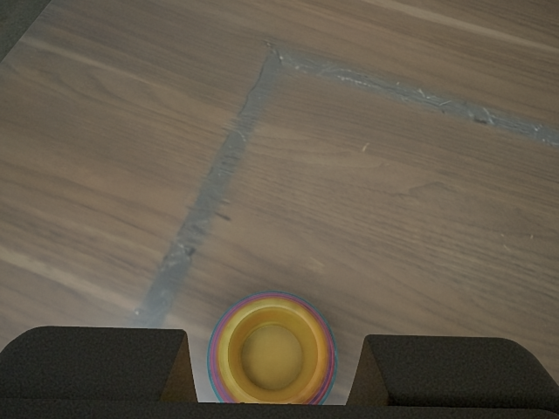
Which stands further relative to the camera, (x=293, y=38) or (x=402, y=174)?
(x=293, y=38)

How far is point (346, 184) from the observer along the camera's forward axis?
328 mm

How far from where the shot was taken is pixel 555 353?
0.934ft

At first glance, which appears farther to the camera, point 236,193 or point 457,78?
point 457,78

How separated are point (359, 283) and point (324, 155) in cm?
10.6

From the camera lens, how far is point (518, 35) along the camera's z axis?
1.291 ft

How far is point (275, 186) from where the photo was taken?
1.066 feet

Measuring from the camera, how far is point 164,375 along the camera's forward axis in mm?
42

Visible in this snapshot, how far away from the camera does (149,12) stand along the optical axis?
38.8 centimetres

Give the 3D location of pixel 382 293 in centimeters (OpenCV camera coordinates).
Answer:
(7.3, 6.0, 29.6)

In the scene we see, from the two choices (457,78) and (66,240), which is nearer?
(66,240)

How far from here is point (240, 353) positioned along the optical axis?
25.2 cm

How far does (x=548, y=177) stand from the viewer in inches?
13.25

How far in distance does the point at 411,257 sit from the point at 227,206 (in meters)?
0.142

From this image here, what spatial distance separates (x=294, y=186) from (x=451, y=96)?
0.164 metres

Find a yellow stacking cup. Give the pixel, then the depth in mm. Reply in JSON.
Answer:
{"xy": [283, 333], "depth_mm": 260}

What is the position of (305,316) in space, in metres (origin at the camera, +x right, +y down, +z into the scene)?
(0.014, 0.058, 0.226)

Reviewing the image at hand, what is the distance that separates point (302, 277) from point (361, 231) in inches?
2.23
